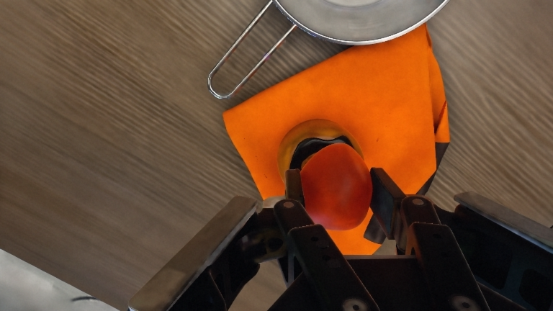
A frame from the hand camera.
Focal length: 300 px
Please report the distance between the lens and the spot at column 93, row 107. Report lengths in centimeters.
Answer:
The spot at column 93, row 107 sits about 23.3 centimeters away.
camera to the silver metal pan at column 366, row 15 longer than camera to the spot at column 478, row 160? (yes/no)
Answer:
No.
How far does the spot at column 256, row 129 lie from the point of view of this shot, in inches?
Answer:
It's roughly 8.7 inches from the lens.
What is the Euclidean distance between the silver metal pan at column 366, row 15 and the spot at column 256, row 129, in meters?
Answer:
Somewhere around 0.107 meters.
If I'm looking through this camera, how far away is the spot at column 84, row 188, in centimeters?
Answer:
Approximately 25.7 centimeters.
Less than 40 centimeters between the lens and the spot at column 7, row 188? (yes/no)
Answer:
Yes.
